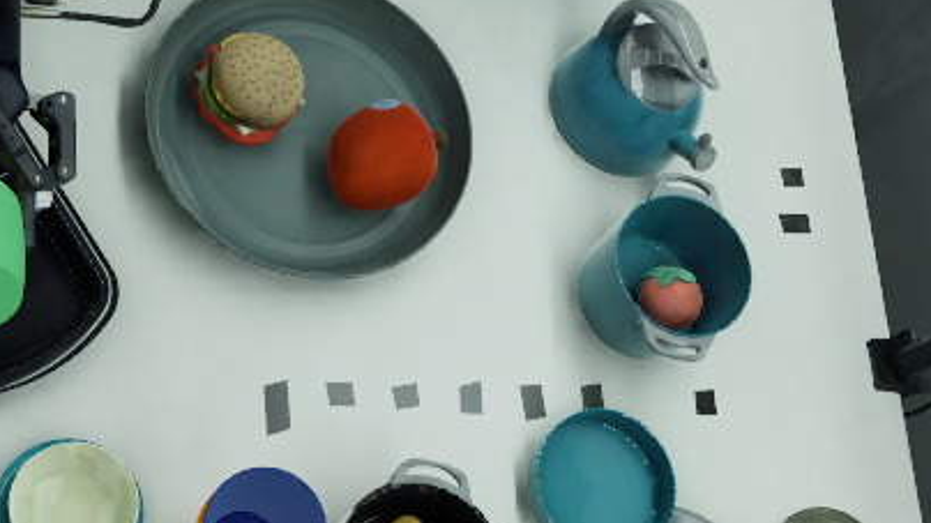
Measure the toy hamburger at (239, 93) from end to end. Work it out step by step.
Actual size ≈ 8.1 cm
Opposite edges: (210, 124), (287, 46)
Apparent size = √((287 - 210)² + (124 - 46)²) = 110 px
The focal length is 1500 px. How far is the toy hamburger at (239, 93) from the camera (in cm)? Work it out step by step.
Depth = focal length × actual size / apparent size = 1500 × 8.1 / 110 = 110.5 cm
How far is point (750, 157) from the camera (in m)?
1.275
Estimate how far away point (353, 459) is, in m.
1.082
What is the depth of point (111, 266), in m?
1.070
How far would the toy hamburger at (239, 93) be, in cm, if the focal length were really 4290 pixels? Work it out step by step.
Depth = focal length × actual size / apparent size = 4290 × 8.1 / 110 = 315.9 cm
